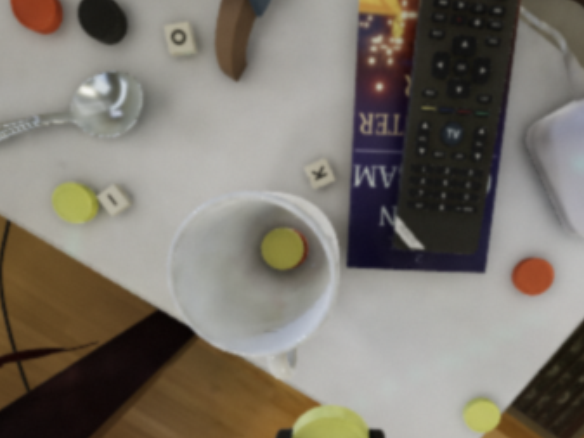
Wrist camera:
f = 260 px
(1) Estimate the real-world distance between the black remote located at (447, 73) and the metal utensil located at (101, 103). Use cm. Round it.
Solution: 25 cm.
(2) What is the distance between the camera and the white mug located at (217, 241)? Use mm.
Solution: 180 mm.
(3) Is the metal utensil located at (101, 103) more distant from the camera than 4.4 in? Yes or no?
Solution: Yes.
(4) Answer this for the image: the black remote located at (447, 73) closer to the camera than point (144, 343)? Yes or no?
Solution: Yes.
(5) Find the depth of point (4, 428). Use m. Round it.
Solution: 0.40 m.
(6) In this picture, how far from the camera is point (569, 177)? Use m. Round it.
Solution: 0.15 m.
